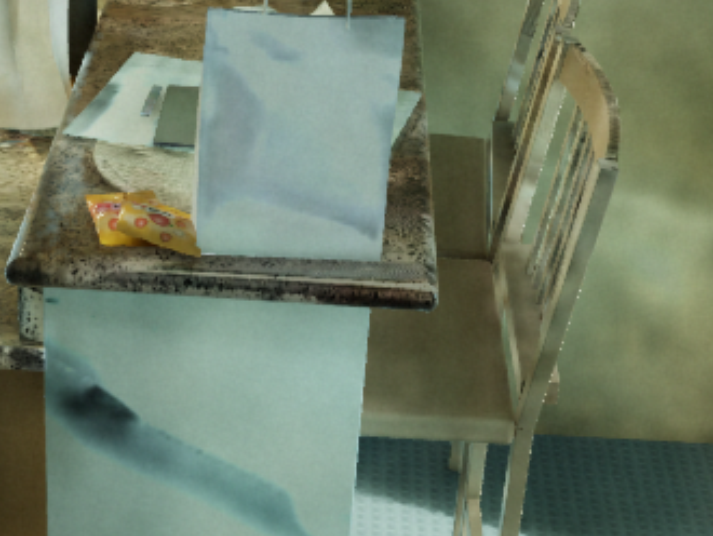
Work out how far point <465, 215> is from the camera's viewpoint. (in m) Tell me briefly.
2.84 meters.
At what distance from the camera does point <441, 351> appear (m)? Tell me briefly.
Looks like 2.45 meters.
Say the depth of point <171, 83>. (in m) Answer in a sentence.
It's about 2.50 meters away.
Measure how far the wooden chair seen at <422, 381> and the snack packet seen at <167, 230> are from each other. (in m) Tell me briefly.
Somewhere around 0.48 meters.
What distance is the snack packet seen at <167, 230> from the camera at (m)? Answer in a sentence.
Its depth is about 2.06 meters.
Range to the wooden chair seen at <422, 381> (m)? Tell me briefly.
Approximately 2.37 meters.
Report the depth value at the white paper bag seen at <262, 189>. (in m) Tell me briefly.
Estimated at 2.02 meters.
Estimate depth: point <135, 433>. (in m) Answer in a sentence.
It's 2.14 meters away.
